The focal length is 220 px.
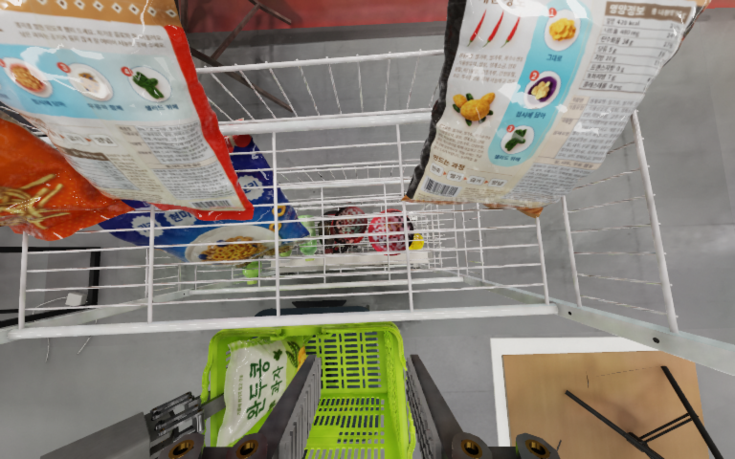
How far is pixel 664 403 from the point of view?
1.06 meters

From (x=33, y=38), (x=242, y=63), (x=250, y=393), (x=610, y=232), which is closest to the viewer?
(x=33, y=38)

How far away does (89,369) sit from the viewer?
3.778 ft

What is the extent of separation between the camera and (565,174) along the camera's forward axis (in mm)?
185

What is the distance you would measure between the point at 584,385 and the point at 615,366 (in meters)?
0.19

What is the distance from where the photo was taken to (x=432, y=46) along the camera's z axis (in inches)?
49.53

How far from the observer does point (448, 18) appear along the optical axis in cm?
14.8

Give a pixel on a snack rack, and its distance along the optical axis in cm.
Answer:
(674,342), 15.7 cm

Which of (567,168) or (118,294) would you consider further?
(118,294)

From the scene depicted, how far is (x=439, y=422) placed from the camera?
8.1 cm

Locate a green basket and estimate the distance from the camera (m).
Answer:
(320, 438), 0.429 m

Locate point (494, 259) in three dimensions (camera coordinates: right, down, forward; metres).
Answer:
(0.674, 0.160, 1.154)

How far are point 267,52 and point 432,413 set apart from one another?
1.74 m

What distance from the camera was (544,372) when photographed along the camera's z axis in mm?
1088

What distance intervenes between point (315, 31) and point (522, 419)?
2.38 m

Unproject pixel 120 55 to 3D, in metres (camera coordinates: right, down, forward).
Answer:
(-0.164, -0.115, 0.144)

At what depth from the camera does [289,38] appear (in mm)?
1280

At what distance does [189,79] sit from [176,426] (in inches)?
18.11

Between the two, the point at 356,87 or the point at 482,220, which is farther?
the point at 356,87
